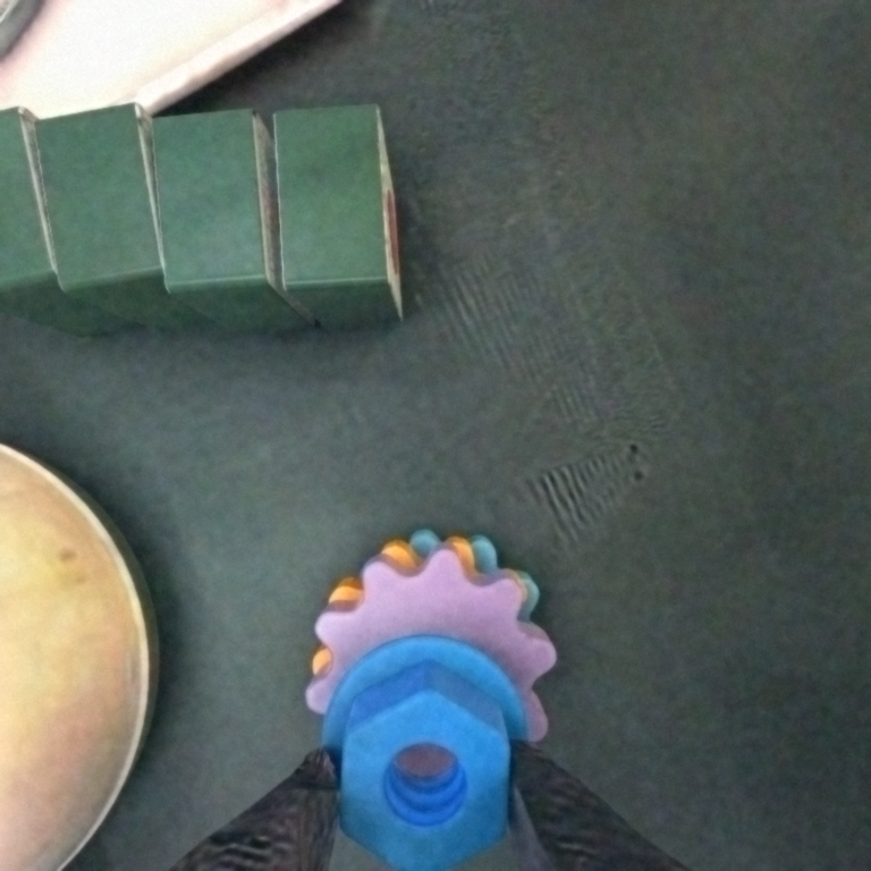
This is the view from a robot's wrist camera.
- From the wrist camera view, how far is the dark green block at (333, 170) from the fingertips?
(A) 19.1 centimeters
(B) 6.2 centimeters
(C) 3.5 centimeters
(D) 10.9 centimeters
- (D)
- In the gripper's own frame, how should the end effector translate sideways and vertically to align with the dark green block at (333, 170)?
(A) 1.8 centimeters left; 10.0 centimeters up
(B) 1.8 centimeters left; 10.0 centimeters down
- (A)
